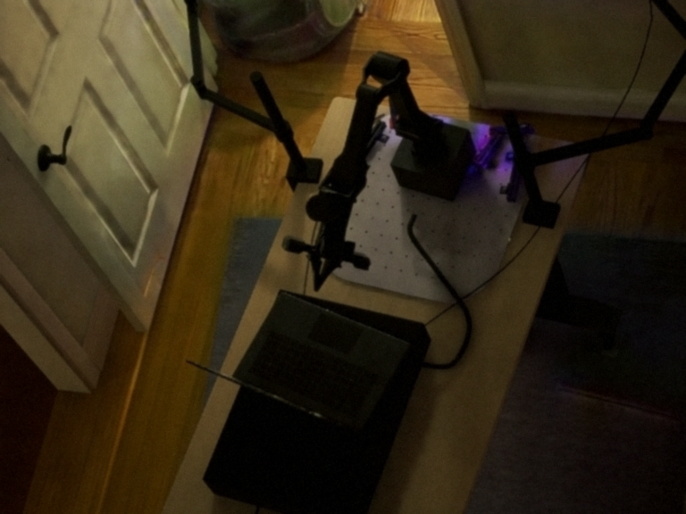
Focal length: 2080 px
Nearer to camera: the point at (x=172, y=207), or the laptop at (x=347, y=384)? The laptop at (x=347, y=384)
Measure the straight-line distance from the point at (x=62, y=286) to the point at (x=194, y=132). I need it in feet. No need to be exact. Write numbers in words. Two feet
how about the point at (x=194, y=132), is it farther than 30 feet from the camera
(yes/no) No
camera to the point at (x=162, y=103) distance pls
I need it in feet. No need to be exact. Write numbers in words. Nineteen feet
Please determine how far apart the laptop at (x=347, y=384) and the point at (x=163, y=152) are. I need it in feet. No need to be exact. Write numbers in words. Five feet
